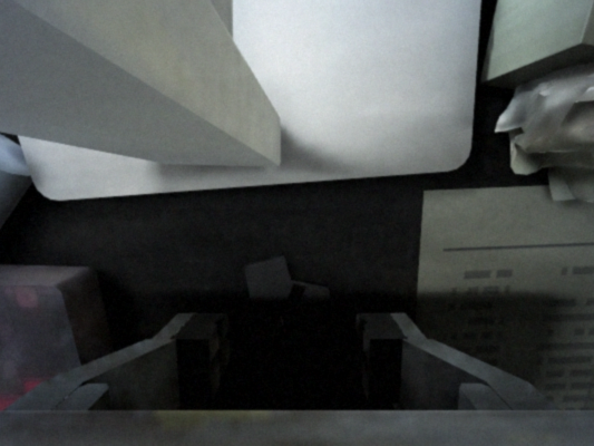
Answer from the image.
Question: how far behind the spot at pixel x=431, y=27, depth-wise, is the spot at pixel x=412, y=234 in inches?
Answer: Roughly 0.9 in.

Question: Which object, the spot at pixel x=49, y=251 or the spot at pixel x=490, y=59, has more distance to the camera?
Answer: The spot at pixel x=49, y=251.

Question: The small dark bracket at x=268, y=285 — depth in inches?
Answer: Roughly 3.6 in.

